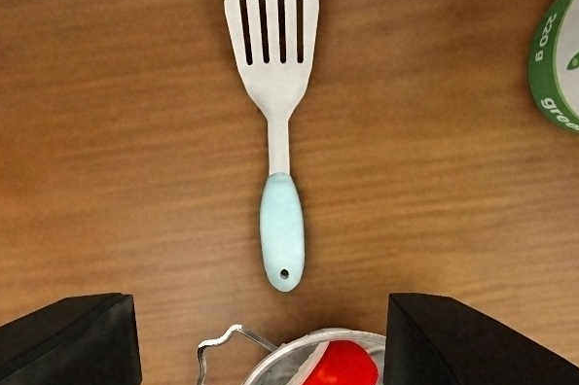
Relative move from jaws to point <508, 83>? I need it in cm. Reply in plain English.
To get to point <508, 83>: 10 cm to the right, 7 cm up and 9 cm forward.
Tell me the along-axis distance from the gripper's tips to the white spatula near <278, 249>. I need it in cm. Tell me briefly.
About 8 cm along the axis.
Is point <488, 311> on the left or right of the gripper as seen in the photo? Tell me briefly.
Pretty sure it's right.
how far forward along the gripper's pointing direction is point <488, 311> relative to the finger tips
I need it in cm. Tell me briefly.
9 cm more.
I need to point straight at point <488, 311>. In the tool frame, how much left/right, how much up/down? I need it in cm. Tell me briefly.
It's 11 cm to the right and 4 cm down.
